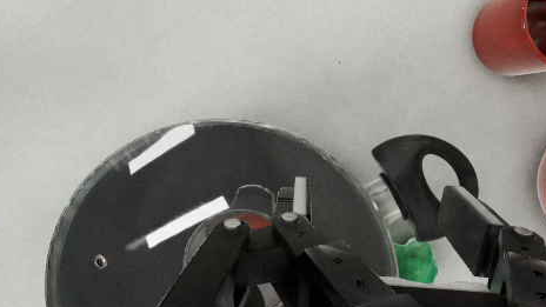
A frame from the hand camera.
- The spot at 61,59 further away than the spoon at 543,22? Return JSON.
- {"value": true}
- Any idea how far the spoon at 543,22 is from the spot at 451,20 (m)? Return JSON.
- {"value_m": 0.074}
- Which one is more distant from the lens: the spot at 499,55 or the spot at 470,188? Return JSON.
- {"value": "spot at 499,55"}
- Distance from the spot at 470,188 to the spot at 61,59 (m)? Return JSON.
- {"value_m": 0.373}
- Estimate how far from the lens the spot at 451,20 is. Use m. Return JSON.
- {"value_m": 0.324}
